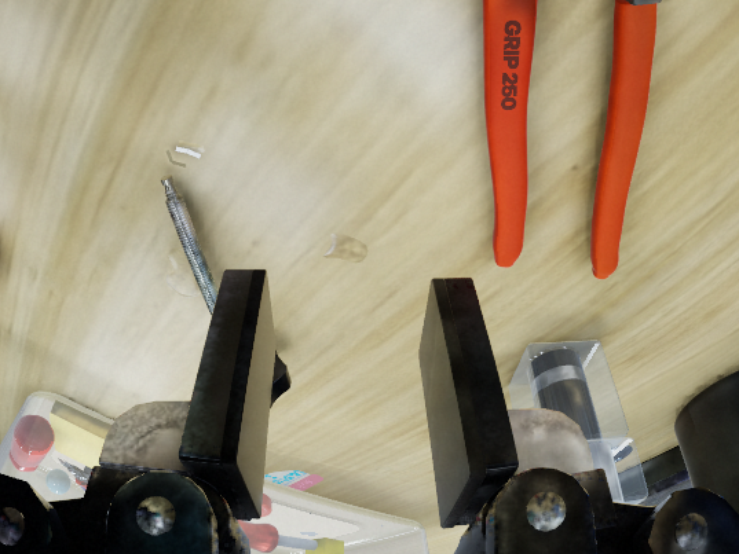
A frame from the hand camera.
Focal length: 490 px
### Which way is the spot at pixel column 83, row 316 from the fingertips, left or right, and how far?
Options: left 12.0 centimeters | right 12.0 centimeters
left 12.0 centimeters

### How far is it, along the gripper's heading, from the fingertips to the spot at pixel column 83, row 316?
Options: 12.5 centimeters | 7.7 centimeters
7.7 centimeters

